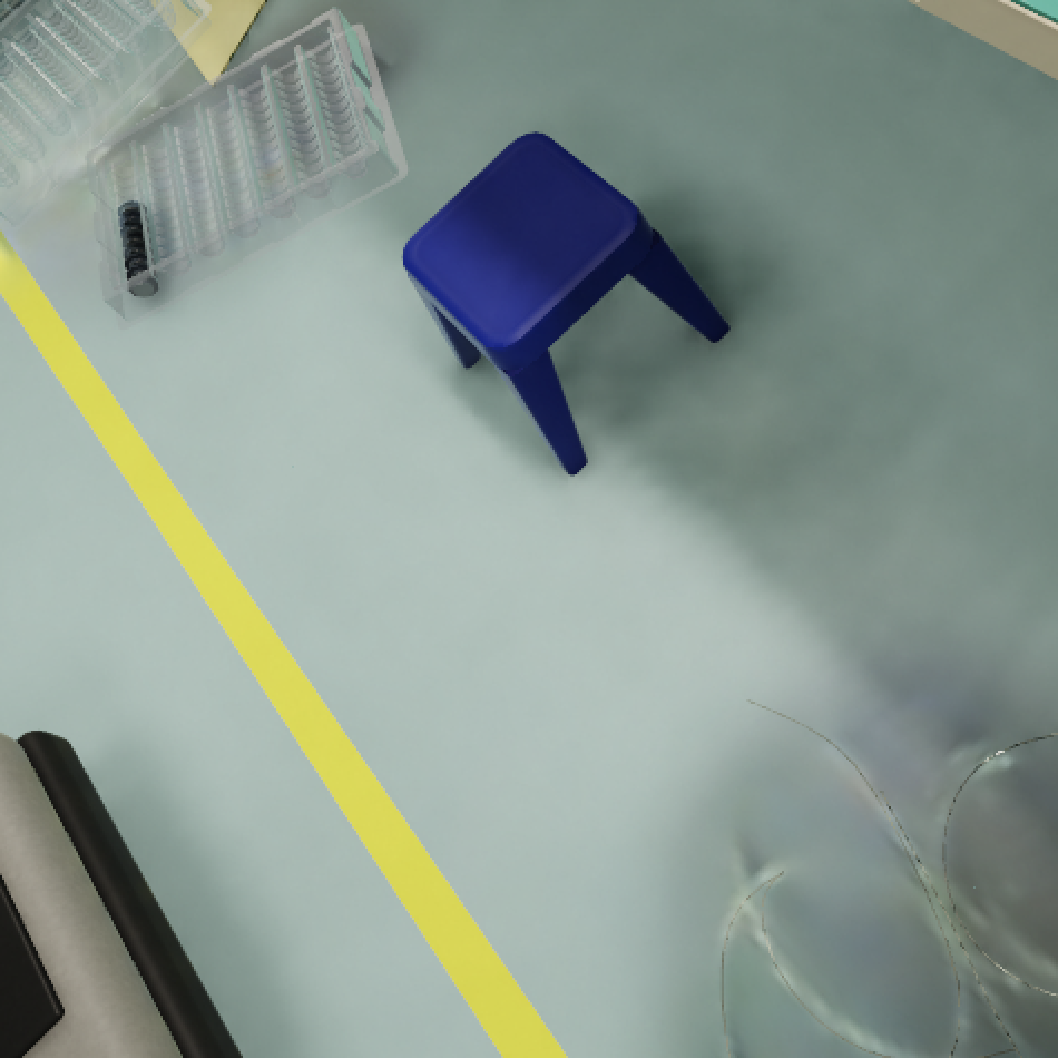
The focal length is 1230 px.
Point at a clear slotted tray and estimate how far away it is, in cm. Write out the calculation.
Position in the image: (208, 159)
Endpoints: (98, 240), (382, 85)
Span in the image = √((382 - 98)² + (240 - 85)²) = 324 px
Actual span ≈ 43.2 cm
Depth = focal length × actual span / span in the image = 1230 × 43.2 / 324 = 164.0 cm
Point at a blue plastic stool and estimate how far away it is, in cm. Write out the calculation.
Position in the image: (571, 250)
Endpoints: (487, 359), (643, 215)
Span in the image = √((643 - 487)² + (359 - 215)²) = 212 px
Actual span ≈ 19.1 cm
Depth = focal length × actual span / span in the image = 1230 × 19.1 / 212 = 110.8 cm
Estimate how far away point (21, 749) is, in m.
1.219
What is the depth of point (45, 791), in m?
1.221
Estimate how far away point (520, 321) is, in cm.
111.4
